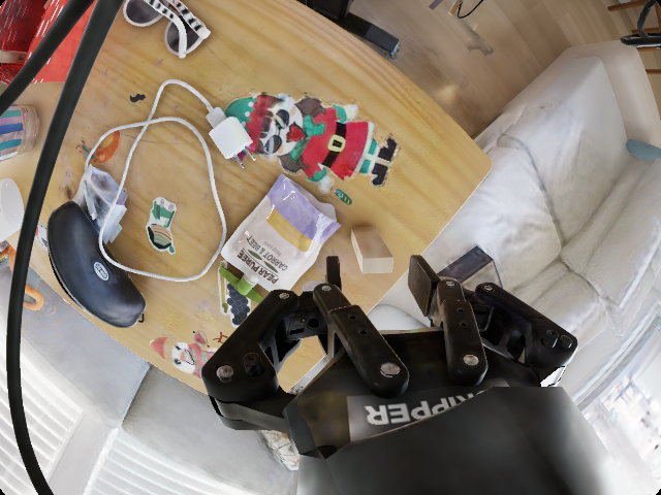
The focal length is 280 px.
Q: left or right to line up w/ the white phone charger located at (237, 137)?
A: left
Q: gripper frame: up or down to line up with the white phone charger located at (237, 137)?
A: up
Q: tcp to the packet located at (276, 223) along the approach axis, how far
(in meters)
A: ~0.093m
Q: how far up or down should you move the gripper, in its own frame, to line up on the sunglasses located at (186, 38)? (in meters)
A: up 0.191m
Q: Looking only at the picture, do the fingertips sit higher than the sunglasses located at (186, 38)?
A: no
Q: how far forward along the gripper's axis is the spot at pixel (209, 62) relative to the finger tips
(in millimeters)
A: ~108mm
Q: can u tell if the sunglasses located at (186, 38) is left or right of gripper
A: left
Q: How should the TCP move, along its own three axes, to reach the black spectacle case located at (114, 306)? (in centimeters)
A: left 25.4cm; down 6.8cm; forward 4.5cm
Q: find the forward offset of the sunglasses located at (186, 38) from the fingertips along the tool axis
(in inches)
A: ~3.9in
